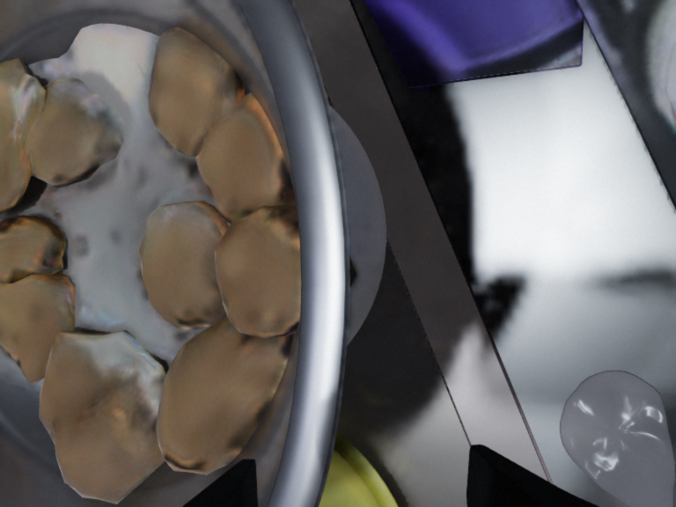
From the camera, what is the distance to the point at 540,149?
35.6cm

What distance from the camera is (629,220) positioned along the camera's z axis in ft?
1.12

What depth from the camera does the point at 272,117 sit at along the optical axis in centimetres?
22.6

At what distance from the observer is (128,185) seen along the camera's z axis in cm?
29.4

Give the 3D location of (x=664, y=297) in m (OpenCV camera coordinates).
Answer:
(0.195, 0.027, 0.338)

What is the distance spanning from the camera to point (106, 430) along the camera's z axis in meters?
0.28

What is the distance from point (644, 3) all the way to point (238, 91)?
0.721 ft

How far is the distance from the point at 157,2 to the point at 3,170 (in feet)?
0.42

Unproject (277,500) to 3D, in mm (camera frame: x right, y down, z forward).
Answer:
(-17, 71, 162)

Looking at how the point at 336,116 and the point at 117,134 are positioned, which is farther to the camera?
the point at 336,116

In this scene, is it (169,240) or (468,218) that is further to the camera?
(468,218)

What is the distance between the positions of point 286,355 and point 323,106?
0.424 ft

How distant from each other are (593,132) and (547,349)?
139 millimetres

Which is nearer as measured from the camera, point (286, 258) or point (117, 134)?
point (286, 258)

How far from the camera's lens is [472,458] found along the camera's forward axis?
0.383 feet

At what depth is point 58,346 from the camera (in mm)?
293

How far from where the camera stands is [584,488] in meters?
0.36
